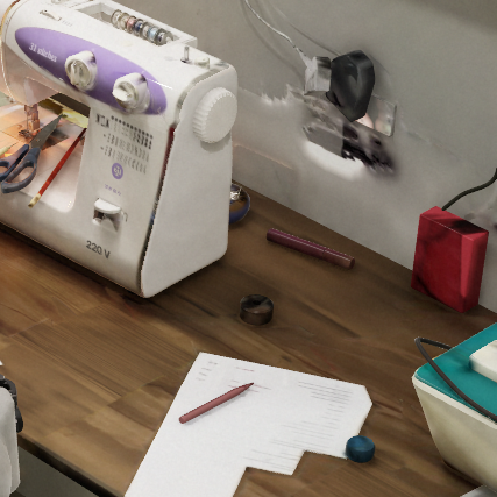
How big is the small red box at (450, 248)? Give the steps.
Actual size ≈ 10.9 cm
Opposite edges: (442, 303), (455, 215)
Apparent size = √((455 - 442)² + (303 - 215)²) = 89 px
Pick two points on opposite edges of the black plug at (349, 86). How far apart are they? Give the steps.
Actual size ≈ 8.3 cm
Opposite edges: (344, 116), (357, 50)
Apparent size = √((357 - 344)² + (116 - 50)²) = 67 px
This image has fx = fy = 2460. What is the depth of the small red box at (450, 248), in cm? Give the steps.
Distance from the camera = focal length · actual size / apparent size = 2460 · 10.9 / 89 = 301.3 cm
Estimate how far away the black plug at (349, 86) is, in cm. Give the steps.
Distance from the camera = focal length · actual size / apparent size = 2460 · 8.3 / 67 = 304.7 cm
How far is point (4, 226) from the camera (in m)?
3.062
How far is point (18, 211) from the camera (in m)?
2.985
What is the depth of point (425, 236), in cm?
292.8
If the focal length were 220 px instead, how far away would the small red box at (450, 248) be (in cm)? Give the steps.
Distance from the camera = focal length · actual size / apparent size = 220 · 10.9 / 89 = 26.9 cm
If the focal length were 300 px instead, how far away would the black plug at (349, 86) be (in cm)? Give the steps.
Distance from the camera = focal length · actual size / apparent size = 300 · 8.3 / 67 = 37.2 cm
